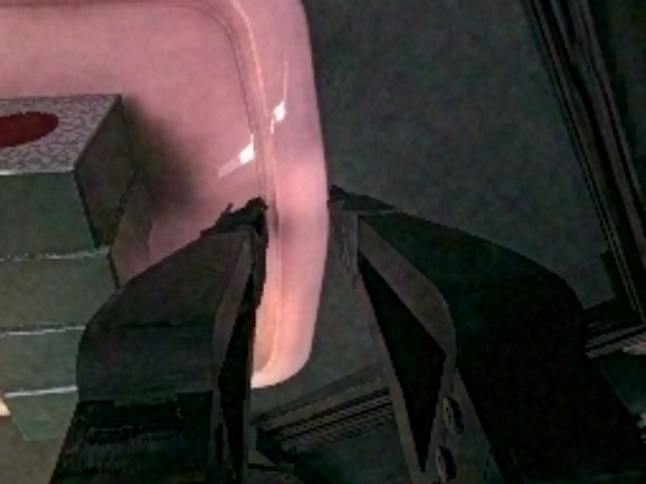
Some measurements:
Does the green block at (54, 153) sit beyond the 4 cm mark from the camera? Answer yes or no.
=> yes
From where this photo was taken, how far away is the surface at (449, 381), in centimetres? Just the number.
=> 7.9
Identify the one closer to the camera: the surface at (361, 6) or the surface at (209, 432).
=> surface at (209, 432)
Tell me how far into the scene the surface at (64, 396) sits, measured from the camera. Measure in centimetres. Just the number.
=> 13.0
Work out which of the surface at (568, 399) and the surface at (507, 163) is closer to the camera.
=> surface at (568, 399)
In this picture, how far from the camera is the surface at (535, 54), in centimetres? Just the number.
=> 25.6
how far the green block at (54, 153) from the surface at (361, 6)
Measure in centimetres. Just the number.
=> 18.9
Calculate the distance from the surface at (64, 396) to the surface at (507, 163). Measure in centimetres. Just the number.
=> 26.9
